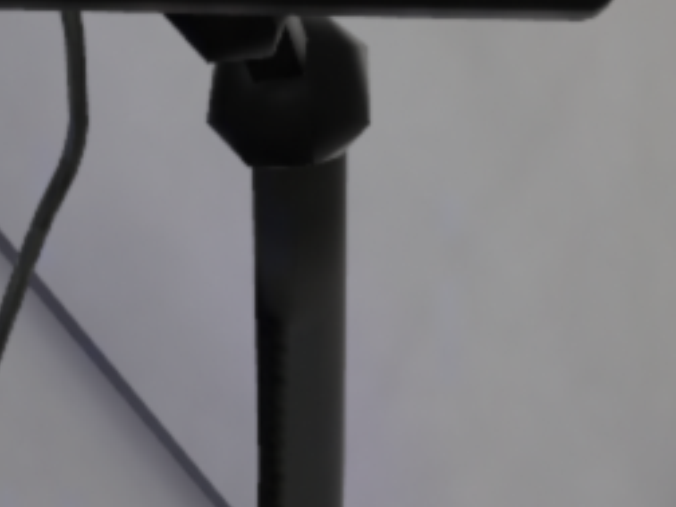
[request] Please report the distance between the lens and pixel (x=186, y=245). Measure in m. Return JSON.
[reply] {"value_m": 1.48}
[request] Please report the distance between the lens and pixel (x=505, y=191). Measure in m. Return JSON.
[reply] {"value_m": 1.27}
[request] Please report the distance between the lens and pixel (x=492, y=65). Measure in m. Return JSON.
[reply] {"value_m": 1.25}
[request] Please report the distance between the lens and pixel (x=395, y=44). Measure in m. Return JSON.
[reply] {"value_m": 1.30}
